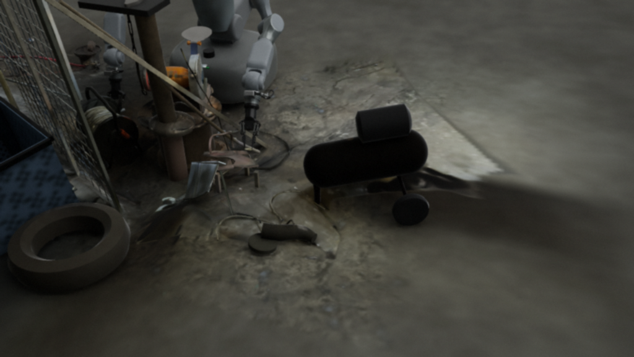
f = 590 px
the small black air compressor at x=392, y=141–the metal pole at x=166, y=113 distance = 98 cm
the long cream strip at x=187, y=93 compared to the wire mesh panel at x=41, y=13, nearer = the wire mesh panel
depth to the pink metal bracket at x=241, y=160 = 254 cm
the metal pole at x=166, y=113 z-depth = 253 cm
